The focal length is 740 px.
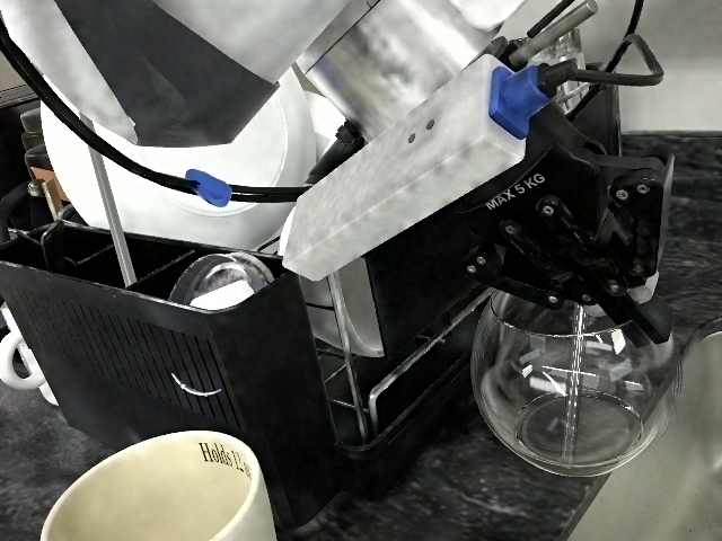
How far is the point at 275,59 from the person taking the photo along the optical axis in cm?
23.7

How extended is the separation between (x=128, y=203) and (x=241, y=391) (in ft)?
0.717

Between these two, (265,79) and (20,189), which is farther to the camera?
(20,189)

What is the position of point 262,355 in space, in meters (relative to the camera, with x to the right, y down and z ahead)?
(-0.050, 0.043, 0.376)

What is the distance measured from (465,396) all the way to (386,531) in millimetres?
118

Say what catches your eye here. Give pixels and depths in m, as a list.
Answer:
- thin grey rod (102, 178): 0.500 m

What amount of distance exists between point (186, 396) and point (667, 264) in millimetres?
441

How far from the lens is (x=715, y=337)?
0.565 metres

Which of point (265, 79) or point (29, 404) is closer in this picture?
point (265, 79)

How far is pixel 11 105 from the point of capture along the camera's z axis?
39.59 inches

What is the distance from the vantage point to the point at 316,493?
1.396 feet

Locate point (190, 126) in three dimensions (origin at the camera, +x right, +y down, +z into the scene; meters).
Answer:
(-0.053, -0.045, 0.231)

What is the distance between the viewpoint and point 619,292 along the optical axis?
0.380 metres

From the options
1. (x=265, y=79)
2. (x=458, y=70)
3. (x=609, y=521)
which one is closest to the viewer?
(x=265, y=79)

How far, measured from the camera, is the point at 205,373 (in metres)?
0.391

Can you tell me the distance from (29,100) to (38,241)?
0.564 m

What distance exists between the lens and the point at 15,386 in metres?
0.582

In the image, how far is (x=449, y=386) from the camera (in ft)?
1.584
